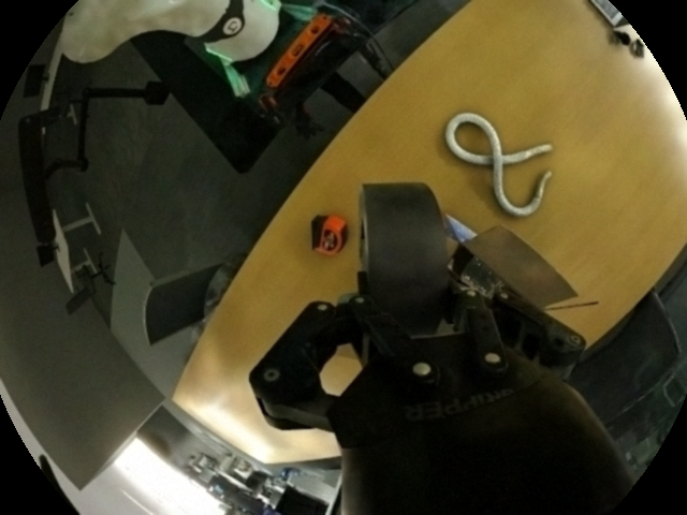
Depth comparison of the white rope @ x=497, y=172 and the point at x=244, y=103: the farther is the point at x=244, y=103.
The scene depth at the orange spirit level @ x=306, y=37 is 37 centimetres.
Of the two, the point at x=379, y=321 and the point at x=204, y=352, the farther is the point at x=204, y=352.
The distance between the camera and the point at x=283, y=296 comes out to 70 centimetres.
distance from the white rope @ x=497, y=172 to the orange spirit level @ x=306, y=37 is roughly 46 centimetres
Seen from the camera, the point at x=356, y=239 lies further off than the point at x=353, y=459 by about 53 centimetres.
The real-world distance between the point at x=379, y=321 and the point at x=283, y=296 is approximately 64 centimetres.
